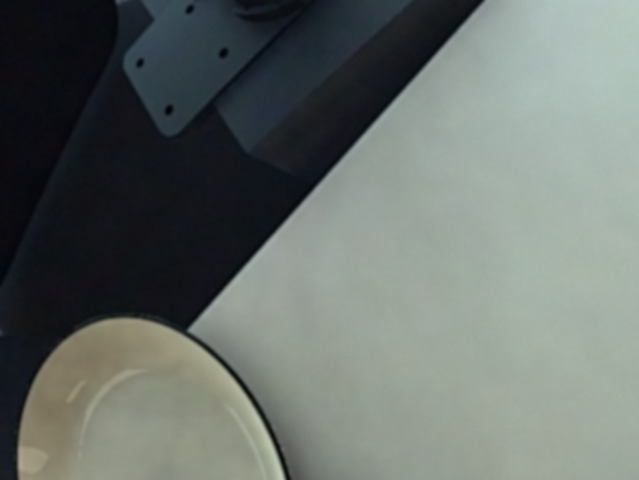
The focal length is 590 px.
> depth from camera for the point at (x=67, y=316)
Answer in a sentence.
The depth of the point at (x=67, y=316) is 61.3 cm.
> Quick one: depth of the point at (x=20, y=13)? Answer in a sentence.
The estimated depth of the point at (x=20, y=13) from the camera is 49.1 cm.
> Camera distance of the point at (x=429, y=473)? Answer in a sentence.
From the lens, the point at (x=429, y=473) is about 22.3 cm away.
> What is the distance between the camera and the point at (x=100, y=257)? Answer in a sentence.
The distance from the camera to the point at (x=100, y=257) is 60.0 cm.
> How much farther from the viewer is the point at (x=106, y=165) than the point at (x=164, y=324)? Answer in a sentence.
How much farther the point at (x=106, y=165) is than the point at (x=164, y=324) from the camera: 36.7 cm.
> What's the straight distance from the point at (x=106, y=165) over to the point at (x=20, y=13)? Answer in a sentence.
From the point at (x=106, y=165) to the point at (x=20, y=13) it is 19.5 cm.
